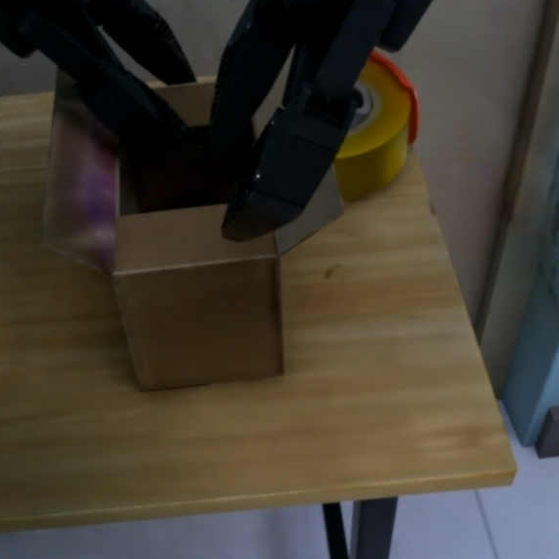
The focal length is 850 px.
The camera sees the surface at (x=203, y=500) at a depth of 505 millimetres.
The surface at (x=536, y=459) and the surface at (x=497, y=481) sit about 916 millimetres from each other.
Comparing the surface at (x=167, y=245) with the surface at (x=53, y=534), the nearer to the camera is the surface at (x=167, y=245).
